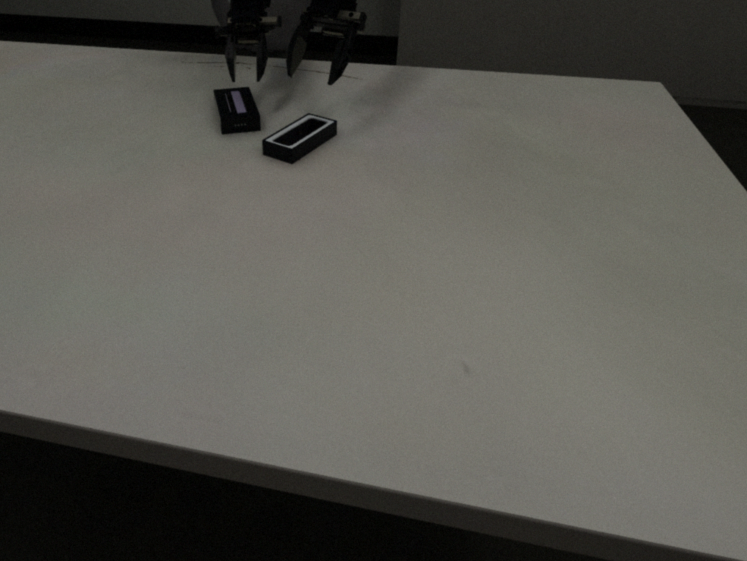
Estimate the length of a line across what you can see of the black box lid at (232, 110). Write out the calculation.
Actual size: about 5.5 cm
Edges: (217, 112), (257, 108)
Size in pixels = sqrt((257 - 217)^2 + (112 - 108)^2) = 40 px
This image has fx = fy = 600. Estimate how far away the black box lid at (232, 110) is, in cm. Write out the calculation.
Depth = focal length * actual size / size in pixels = 600 * 5.5 / 40 = 82.5 cm
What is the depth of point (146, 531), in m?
1.15
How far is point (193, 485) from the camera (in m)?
1.23
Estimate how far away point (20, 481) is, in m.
1.24
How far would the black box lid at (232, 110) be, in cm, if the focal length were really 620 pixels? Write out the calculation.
Depth = focal length * actual size / size in pixels = 620 * 5.5 / 40 = 85.2 cm
